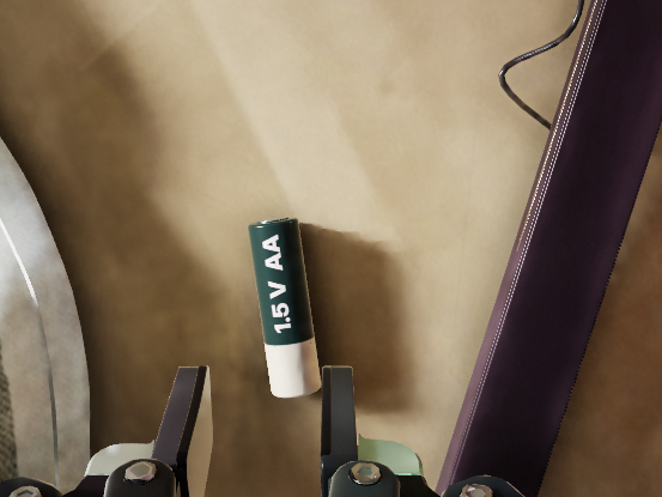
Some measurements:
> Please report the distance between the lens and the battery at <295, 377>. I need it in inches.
8.8 in
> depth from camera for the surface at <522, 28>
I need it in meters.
0.238 m
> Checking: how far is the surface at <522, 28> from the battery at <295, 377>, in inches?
4.7 in
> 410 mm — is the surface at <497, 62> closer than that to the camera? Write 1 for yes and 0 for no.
1
